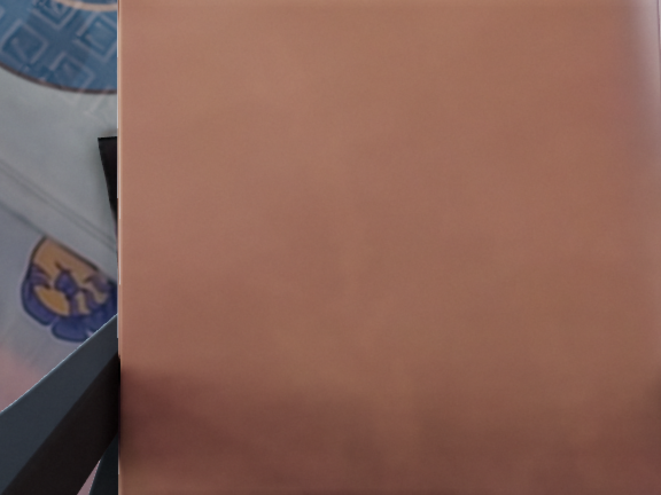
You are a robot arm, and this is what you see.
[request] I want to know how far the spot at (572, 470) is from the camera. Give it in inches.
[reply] 2.8 inches
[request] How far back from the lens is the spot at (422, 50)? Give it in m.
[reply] 0.074 metres
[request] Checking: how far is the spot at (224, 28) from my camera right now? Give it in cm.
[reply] 7.5 centimetres
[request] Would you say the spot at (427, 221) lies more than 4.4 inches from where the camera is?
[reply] No
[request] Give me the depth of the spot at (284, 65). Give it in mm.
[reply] 74 millimetres
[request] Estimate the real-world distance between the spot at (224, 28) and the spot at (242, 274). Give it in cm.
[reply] 3.0 centimetres
